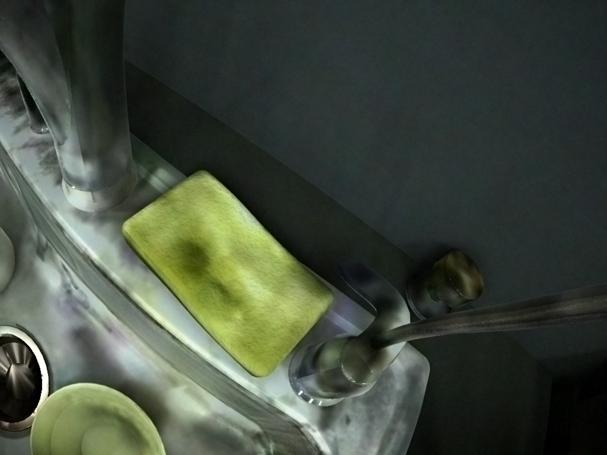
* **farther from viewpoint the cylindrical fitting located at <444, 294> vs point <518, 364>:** Point <518, 364>
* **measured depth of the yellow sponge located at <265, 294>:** 6 inches
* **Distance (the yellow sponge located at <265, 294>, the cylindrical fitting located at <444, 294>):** 5 inches
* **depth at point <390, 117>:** 7 inches
